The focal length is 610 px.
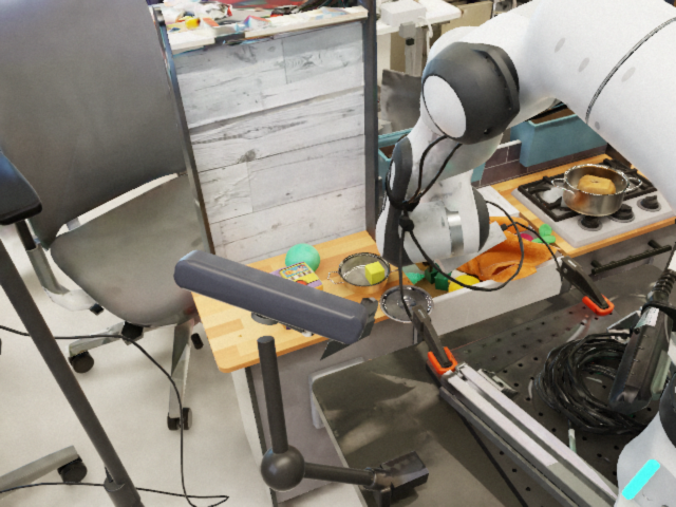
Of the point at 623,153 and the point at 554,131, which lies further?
the point at 554,131

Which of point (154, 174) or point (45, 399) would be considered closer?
point (154, 174)

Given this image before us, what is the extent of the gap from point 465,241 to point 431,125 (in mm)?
257

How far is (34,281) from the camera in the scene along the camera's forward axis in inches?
82.87

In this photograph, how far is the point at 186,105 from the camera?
0.991 meters

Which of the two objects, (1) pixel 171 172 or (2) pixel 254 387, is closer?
(2) pixel 254 387

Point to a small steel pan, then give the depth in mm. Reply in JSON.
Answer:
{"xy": [361, 285], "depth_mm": 1133}

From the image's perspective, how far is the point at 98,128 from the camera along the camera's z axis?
1.468 meters

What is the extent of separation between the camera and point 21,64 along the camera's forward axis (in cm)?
130.1

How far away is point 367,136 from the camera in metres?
1.161

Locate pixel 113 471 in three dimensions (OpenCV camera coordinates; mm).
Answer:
(-289, 281, 782)

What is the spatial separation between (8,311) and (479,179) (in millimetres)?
1574

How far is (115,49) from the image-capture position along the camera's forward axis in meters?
1.421

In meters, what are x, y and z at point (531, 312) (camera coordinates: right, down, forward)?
(0.293, 0.089, 0.920)

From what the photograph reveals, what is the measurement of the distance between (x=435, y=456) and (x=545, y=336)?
0.832 ft

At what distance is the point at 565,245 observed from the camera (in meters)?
1.250

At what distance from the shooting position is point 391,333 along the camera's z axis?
1172mm

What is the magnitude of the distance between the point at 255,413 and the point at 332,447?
10.11 inches

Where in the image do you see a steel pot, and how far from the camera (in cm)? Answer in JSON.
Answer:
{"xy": [599, 201], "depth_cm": 122.6}

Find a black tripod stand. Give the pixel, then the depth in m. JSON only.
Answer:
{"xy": [68, 380], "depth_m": 0.667}
